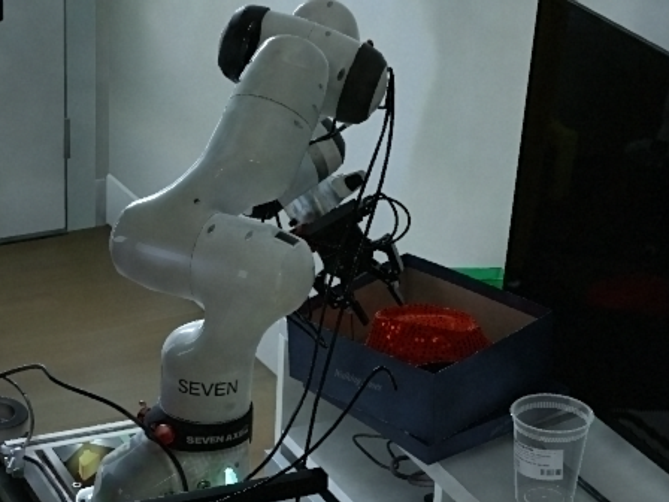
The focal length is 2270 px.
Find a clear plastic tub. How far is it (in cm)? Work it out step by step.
Pixel: (554, 432)
Edges: (513, 452), (583, 452)
Span in the image = 583 - 513 = 70 px
Physical span ≈ 9.8 cm
Distance = focal length · physical span / span in the image = 2270 · 9.8 / 70 = 317.8 cm
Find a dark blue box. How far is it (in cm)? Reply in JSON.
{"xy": [478, 437], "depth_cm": 332.9}
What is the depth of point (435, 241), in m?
4.14
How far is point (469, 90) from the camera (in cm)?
394.7
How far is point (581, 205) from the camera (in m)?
3.34
